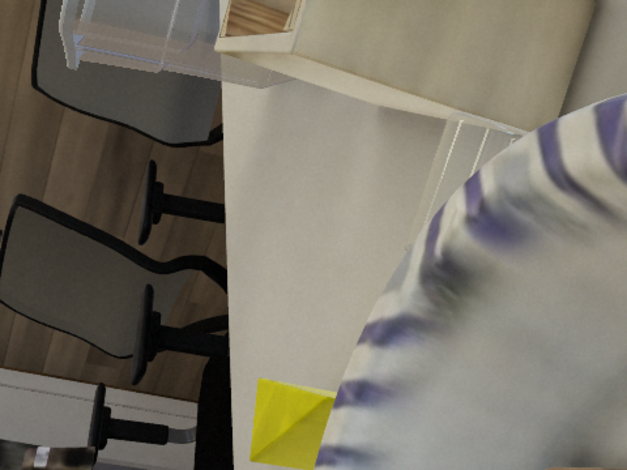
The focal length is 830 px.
the chair at 141,354 camera range	70.1 in
the surface at 579,350 camera range	5.3 in
the surface at 450,46 observed depth	6.8 in
camera range to the surface at 355,233	11.5 in
the chair at 141,354 ↔ the surface at 355,233 distance	61.3 in
the surface at 392,461 depth	6.1 in
